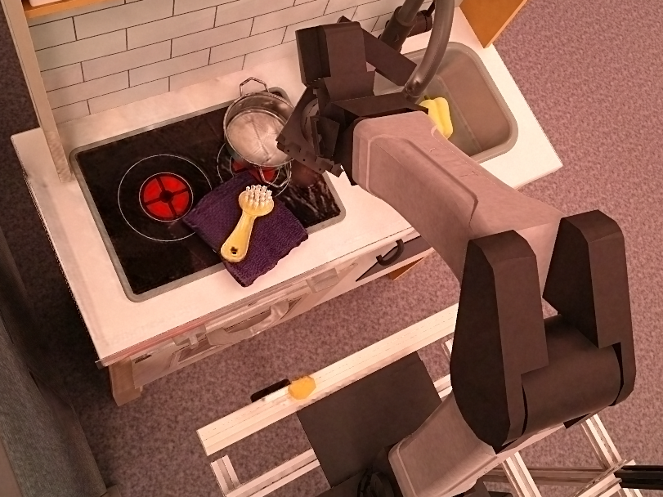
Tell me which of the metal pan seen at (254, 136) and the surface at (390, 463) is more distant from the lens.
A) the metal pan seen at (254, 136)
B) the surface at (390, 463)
A)
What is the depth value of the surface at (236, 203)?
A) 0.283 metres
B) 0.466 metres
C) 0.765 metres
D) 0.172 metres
C)
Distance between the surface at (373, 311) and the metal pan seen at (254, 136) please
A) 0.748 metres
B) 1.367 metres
A)
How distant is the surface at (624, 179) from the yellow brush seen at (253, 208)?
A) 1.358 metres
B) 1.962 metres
A)
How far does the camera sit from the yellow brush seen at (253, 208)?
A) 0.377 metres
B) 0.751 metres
B)
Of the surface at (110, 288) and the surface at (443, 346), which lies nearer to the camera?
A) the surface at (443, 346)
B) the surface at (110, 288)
B)
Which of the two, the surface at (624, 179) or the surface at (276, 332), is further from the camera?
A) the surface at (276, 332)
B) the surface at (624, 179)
B)
